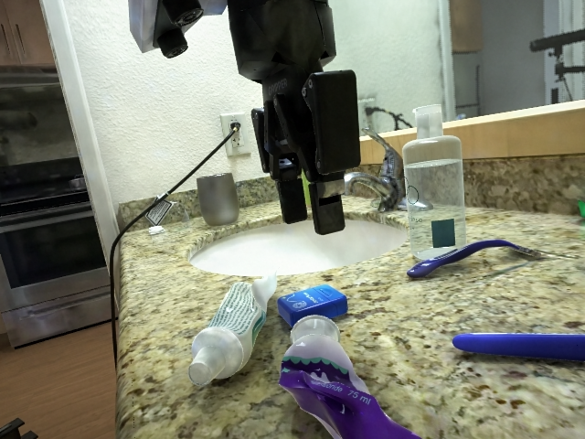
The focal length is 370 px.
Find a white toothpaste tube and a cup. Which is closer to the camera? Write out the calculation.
White toothpaste tube: pixel (239, 325), depth ≈ 24.8 cm
Cup: pixel (222, 207), depth ≈ 78.6 cm
Comparison: 24.8 < 78.6
Closer: white toothpaste tube
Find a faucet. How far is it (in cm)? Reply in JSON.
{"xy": [392, 171], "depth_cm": 68.1}
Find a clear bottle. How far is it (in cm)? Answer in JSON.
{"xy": [441, 216], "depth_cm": 37.2}
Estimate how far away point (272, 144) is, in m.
0.296
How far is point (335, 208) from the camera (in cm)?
25.9
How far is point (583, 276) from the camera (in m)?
0.306
